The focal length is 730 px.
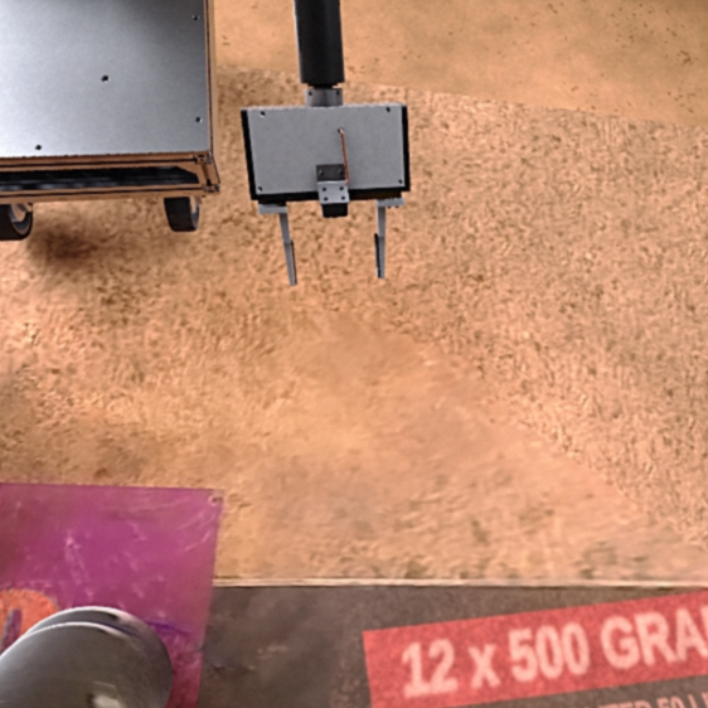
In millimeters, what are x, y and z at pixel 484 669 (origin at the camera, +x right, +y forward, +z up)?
(241, 1333, -569)

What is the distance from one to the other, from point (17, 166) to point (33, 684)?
0.749 meters

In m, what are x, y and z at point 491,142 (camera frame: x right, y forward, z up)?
(0.327, 1.680, 0.498)

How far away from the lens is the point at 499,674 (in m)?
1.331

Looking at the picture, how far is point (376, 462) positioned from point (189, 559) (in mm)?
371

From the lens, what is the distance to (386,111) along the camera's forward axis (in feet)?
2.251

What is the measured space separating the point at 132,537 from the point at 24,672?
0.341 meters

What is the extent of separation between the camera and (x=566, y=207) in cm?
163.3

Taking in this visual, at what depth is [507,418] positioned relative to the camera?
1477 mm

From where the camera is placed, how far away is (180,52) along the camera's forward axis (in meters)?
1.267

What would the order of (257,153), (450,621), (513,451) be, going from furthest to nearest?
(513,451) > (450,621) > (257,153)

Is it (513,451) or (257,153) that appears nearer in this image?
(257,153)

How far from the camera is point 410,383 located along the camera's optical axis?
1.496 m

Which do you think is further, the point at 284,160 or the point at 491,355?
the point at 491,355

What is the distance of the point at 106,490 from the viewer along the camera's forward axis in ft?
4.667

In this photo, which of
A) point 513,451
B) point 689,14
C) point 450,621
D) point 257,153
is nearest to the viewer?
point 257,153

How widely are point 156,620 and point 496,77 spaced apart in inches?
54.28

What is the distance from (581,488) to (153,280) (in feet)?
3.144

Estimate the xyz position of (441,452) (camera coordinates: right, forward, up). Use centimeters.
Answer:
(17.8, 145.3, -19.5)

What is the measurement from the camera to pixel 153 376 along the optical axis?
4.891 feet

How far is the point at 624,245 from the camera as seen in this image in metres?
1.607

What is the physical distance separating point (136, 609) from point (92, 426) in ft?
1.114

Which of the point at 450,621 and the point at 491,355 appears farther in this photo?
the point at 491,355
